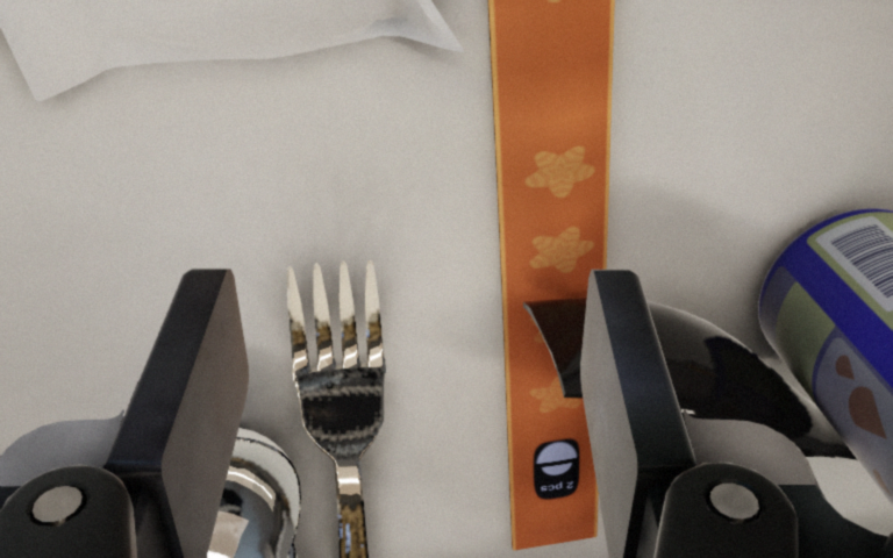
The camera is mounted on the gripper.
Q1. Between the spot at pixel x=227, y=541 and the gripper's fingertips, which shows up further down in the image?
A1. The spot at pixel x=227, y=541.

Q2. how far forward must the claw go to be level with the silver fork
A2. About 0.071 meters.

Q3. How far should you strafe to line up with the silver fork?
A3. Left by 0.022 meters.

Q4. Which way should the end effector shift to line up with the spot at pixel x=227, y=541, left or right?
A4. Left.

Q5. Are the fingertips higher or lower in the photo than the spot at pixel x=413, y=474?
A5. Higher.

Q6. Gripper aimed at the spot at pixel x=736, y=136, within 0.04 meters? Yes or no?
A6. No.

